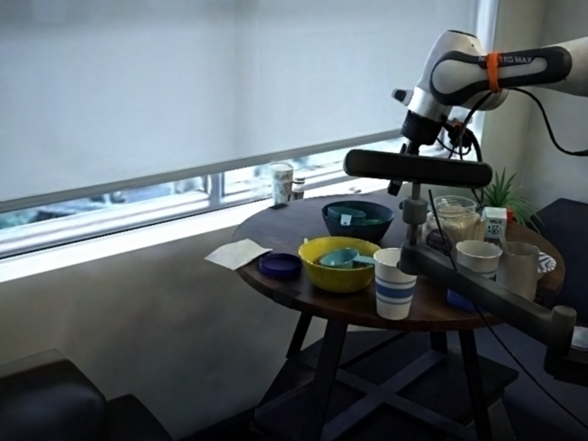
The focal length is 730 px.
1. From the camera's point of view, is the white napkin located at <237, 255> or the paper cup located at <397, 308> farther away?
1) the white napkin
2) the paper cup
1
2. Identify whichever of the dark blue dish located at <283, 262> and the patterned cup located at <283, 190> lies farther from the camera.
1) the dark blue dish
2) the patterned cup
2
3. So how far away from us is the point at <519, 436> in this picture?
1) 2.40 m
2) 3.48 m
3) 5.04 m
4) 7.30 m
1
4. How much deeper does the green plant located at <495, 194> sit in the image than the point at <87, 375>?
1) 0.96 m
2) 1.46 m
1
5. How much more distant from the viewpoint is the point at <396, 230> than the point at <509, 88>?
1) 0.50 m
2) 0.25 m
1
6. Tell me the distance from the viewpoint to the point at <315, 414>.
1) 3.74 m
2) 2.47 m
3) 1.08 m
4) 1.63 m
4
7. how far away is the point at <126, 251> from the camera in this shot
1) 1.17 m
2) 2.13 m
2
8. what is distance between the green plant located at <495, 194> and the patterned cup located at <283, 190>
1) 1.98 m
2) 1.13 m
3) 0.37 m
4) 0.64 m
2
